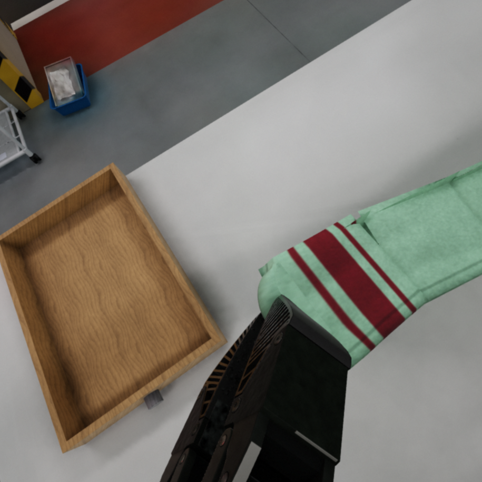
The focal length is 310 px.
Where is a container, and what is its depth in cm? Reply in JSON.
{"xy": [64, 93], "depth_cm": 168.5}
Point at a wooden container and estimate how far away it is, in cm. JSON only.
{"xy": [85, 244], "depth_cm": 44.4}
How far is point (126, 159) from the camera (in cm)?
153.8
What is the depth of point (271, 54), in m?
1.628
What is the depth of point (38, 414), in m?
0.374
